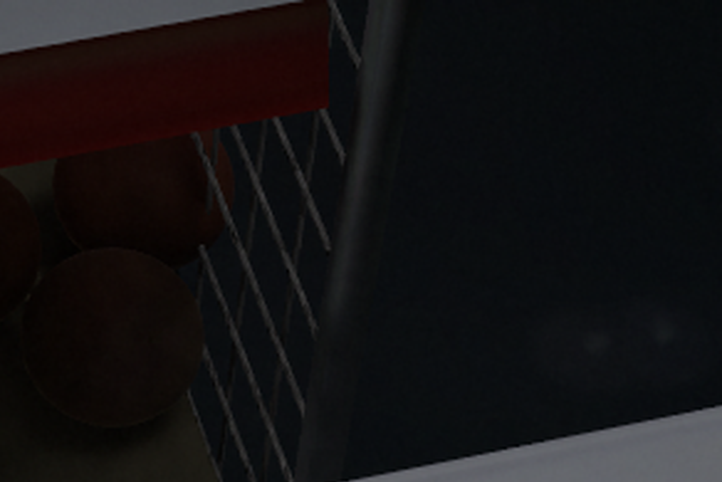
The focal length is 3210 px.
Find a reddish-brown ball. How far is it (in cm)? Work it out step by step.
Pixel: (87, 354)
Endpoints: (47, 272), (177, 402)
Span in the image = √((177 − 47)² + (402 − 272)²) = 184 px
Actual span ≈ 7.7 cm
Depth = focal length × actual span ÷ span in the image = 3210 × 7.7 ÷ 184 = 134.3 cm
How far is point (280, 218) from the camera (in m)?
2.046
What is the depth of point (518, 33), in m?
2.172
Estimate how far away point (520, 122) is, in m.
2.120
